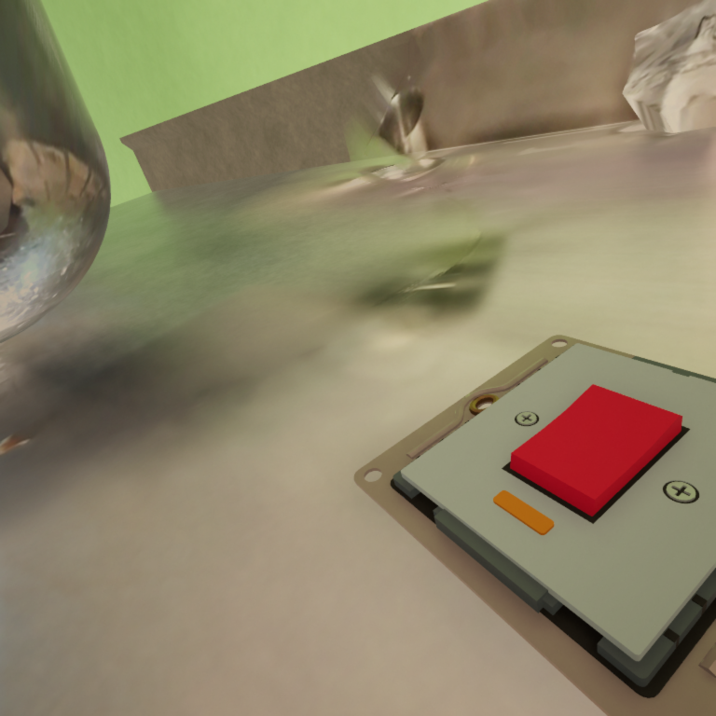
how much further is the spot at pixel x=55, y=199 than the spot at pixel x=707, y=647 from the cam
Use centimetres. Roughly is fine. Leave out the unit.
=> 24
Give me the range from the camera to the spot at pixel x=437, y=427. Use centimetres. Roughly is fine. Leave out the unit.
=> 13
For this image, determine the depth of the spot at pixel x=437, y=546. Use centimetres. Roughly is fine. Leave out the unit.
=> 10
